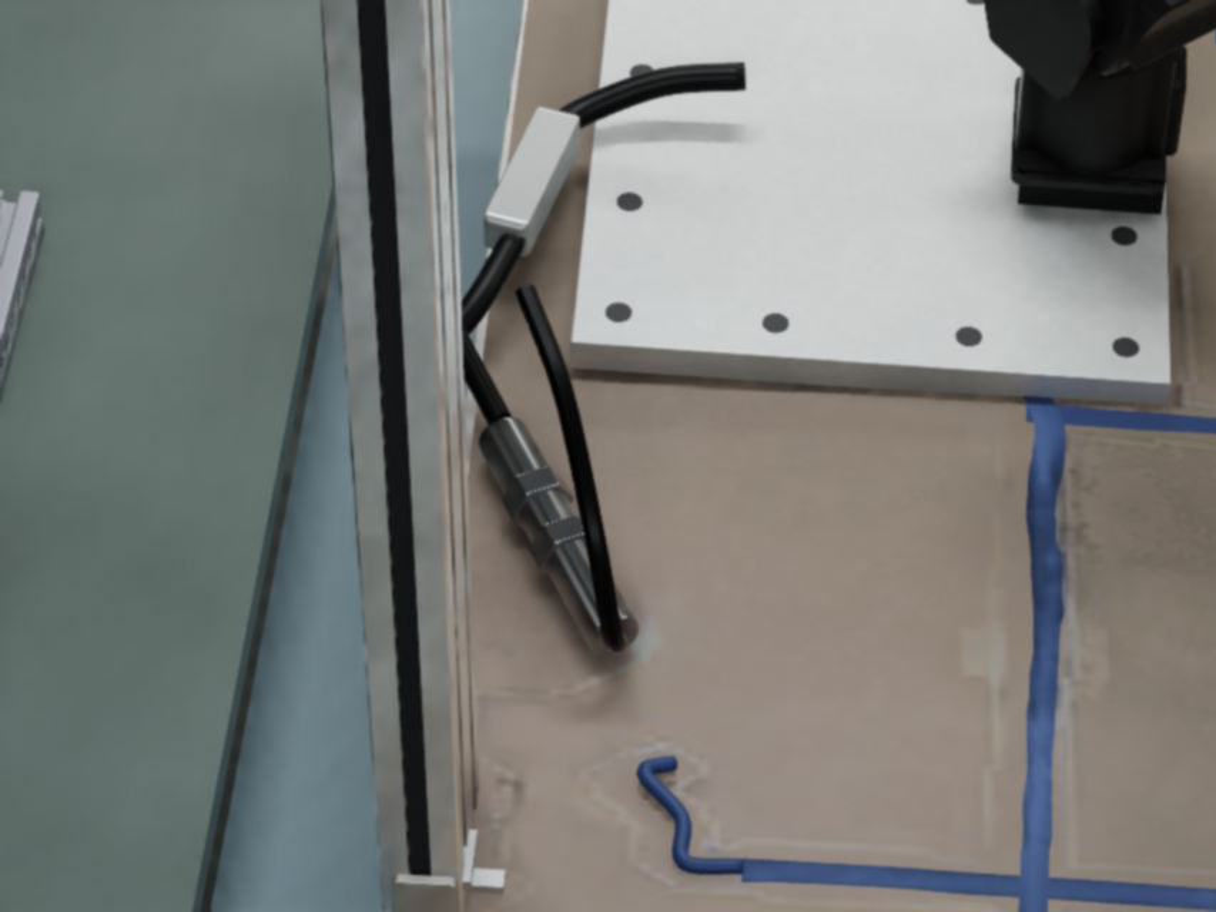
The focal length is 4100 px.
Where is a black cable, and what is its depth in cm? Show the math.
Location: (528, 294)
Edges: (530, 285), (622, 650)
Apparent size = √((622 − 530)² + (650 − 285)²) = 376 px
Real size ≈ 14.4 cm
Distance = focal length × real size ÷ apparent size = 4100 × 14.4 ÷ 376 = 157.0 cm
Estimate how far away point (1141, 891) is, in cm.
152.5
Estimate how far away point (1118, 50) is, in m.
1.64
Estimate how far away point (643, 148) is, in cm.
176.1
